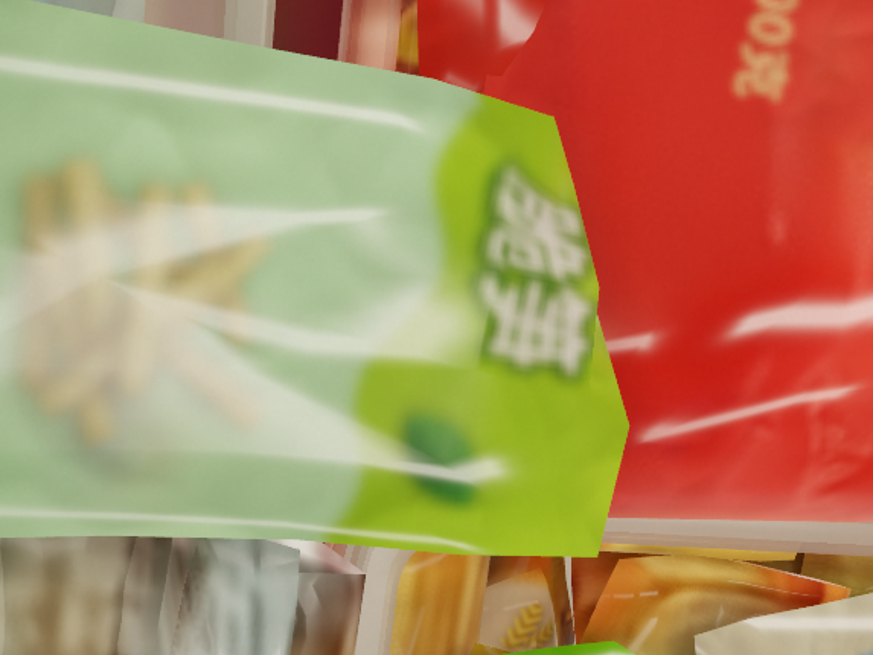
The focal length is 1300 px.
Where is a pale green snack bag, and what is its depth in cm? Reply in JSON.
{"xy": [37, 239], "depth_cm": 18.0}
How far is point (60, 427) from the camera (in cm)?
18.7
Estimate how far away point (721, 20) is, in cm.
26.4
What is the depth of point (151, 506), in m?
0.196
